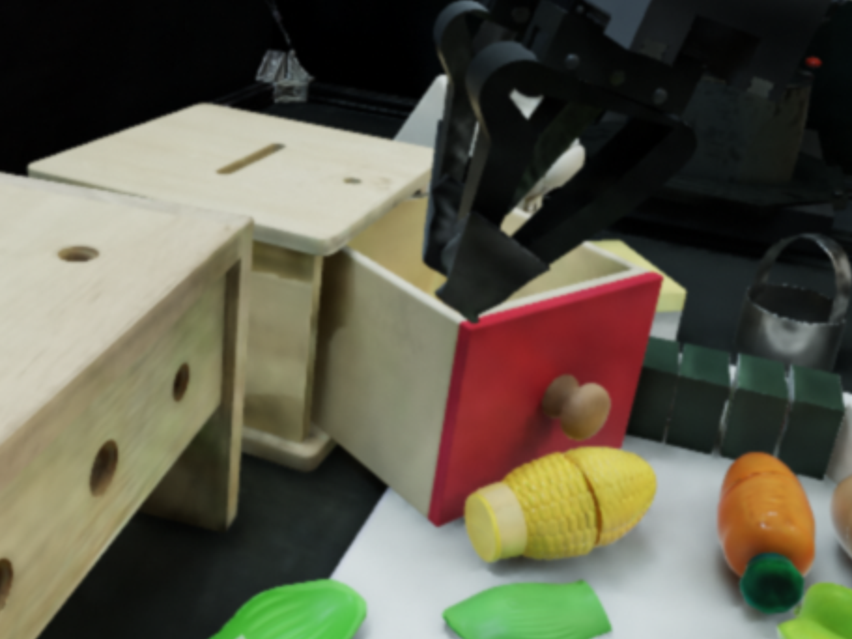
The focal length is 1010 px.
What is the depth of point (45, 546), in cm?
25.8
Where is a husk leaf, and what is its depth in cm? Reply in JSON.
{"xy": [307, 615], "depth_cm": 34.2}
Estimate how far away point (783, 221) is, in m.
0.705
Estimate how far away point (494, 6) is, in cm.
28.4
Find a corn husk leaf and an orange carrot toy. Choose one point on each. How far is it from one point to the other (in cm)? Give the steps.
Corn husk leaf: at (514, 613), depth: about 34.4 cm
Orange carrot toy: at (772, 527), depth: about 36.6 cm
Difference in the image plane: about 10.0 cm
Depth difference = 36.6 - 34.4 = 2.2 cm
Distance = sqrt(difference in the image plane^2 + depth difference^2) = sqrt(10.0^2 + 2.2^2) = 10.2 cm
